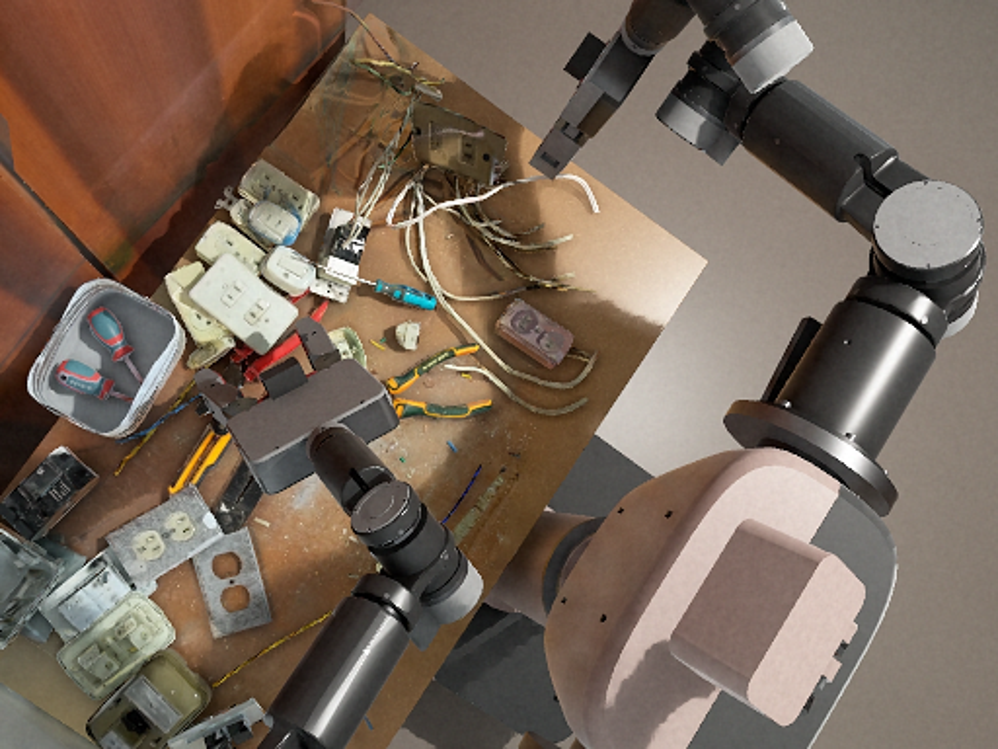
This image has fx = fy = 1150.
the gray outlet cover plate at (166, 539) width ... 0.07 m.
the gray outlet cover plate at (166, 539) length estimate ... 0.11 m.
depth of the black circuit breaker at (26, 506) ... 1.28 m.
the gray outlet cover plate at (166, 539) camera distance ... 1.34 m.
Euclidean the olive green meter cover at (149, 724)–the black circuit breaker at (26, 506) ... 0.28 m.
